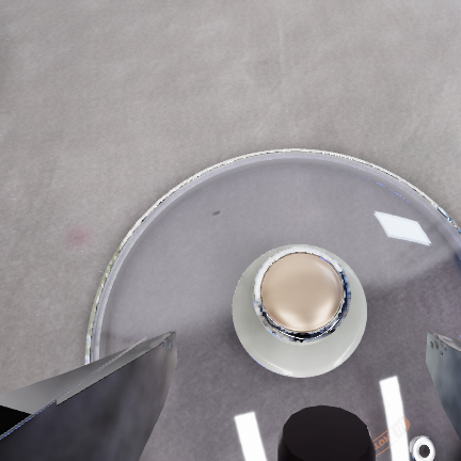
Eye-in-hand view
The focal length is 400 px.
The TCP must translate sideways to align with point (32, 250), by 0.17 meters left.
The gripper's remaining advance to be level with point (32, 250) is 0.14 meters.
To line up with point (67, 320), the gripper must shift left.
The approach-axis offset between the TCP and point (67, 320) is 0.11 meters.
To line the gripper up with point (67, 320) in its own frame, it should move 0.14 meters left and 0.04 meters down.
